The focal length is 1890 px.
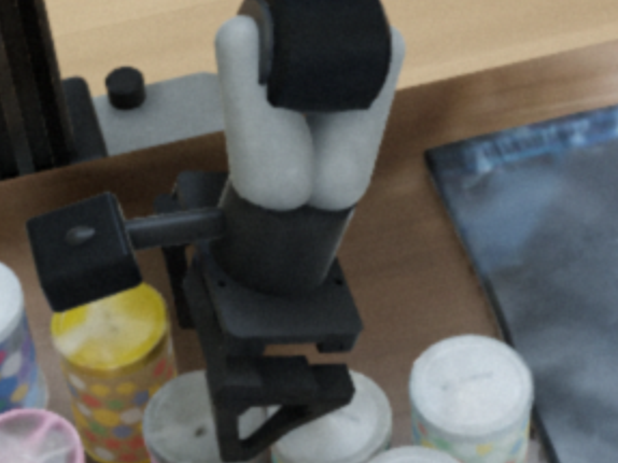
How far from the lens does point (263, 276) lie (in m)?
0.833

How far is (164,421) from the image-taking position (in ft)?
3.100

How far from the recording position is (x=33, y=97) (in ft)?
5.720

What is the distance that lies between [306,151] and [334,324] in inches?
3.26

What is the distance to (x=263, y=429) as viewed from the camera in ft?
2.905

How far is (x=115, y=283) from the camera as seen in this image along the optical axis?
815 millimetres

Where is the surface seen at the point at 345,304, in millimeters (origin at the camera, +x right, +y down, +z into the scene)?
(16, 33, 851)

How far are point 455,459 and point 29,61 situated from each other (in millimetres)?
893

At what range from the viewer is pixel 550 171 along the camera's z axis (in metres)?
1.150

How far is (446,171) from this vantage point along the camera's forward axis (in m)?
1.156

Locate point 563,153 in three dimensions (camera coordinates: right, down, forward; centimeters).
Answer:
(15.6, -4.8, 116.0)

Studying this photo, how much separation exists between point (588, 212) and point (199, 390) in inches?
11.70

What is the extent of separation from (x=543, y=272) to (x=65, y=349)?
0.290 metres

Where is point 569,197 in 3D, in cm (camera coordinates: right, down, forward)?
(15.7, -2.1, 113.7)

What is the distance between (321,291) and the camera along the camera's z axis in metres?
0.852

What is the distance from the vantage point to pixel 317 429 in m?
0.931
